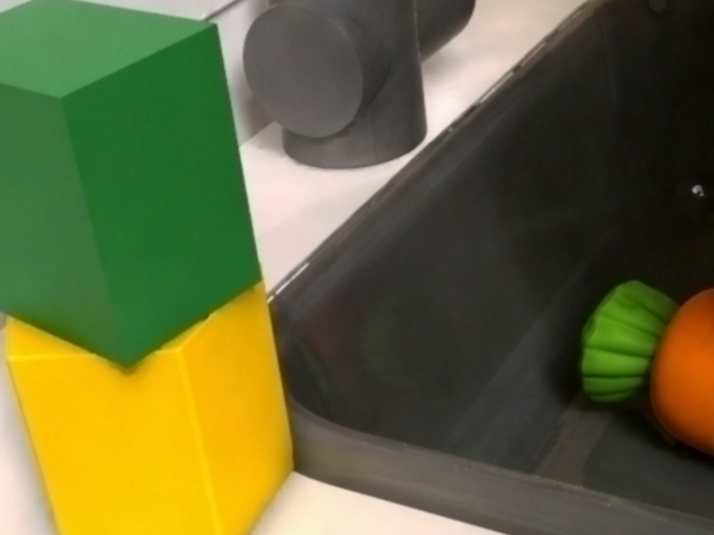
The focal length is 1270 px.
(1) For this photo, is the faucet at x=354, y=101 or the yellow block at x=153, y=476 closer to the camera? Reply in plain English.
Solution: The yellow block is closer to the camera.
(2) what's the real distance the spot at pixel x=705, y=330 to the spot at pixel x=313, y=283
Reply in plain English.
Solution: Straight line: 86 mm.
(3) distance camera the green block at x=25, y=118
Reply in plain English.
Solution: 155 mm or so.
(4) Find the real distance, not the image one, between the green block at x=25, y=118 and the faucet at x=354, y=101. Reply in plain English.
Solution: 143 mm or so.
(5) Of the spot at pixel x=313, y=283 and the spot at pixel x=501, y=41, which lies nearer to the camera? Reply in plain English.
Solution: That's the spot at pixel x=313, y=283.
